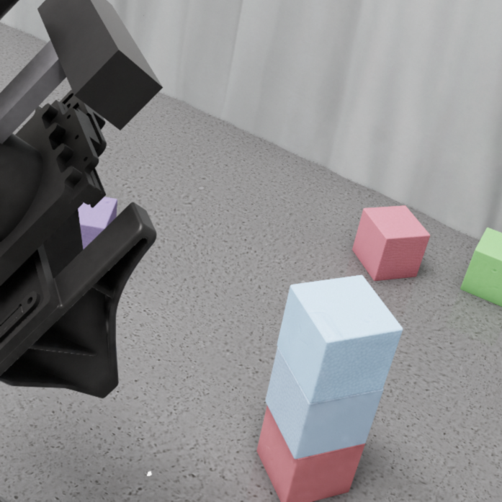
narrower than 100 millimeters, the red block at <406, 241>? (Y/N)

Y.

For the red block at <406, 241> and the blue block at <343, 332>, whose distance to the camera is larger?

The red block.

